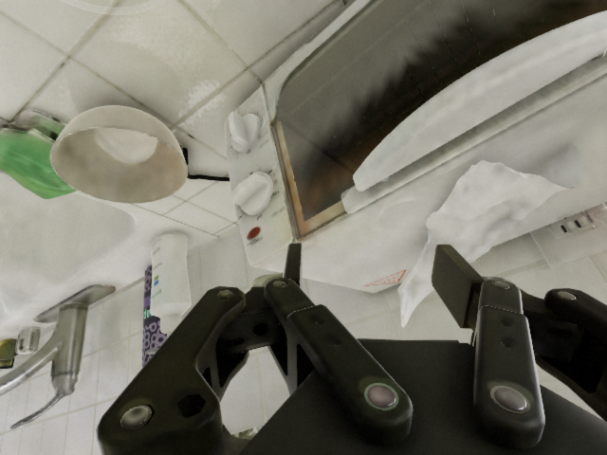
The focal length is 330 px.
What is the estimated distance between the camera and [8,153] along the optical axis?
36.0 centimetres

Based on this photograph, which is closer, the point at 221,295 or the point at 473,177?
the point at 221,295

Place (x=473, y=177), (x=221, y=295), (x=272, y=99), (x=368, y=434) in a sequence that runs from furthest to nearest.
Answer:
(x=272, y=99), (x=473, y=177), (x=221, y=295), (x=368, y=434)

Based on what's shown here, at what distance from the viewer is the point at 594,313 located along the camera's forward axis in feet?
0.32

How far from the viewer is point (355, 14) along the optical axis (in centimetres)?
27.1

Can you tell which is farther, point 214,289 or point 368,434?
point 214,289

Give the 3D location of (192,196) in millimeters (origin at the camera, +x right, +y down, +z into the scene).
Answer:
(-173, -48, 515)

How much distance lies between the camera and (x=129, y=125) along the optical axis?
305 mm

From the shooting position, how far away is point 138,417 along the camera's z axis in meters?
0.07

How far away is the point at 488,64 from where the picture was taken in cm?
15.7

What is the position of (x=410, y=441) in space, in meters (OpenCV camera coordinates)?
(0.021, 0.041, 0.064)

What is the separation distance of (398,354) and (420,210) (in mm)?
182

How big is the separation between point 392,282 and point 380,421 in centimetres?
36.1

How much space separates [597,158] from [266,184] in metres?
0.25

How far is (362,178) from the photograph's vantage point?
205 millimetres

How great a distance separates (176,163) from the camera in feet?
1.29

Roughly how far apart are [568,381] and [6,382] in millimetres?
871
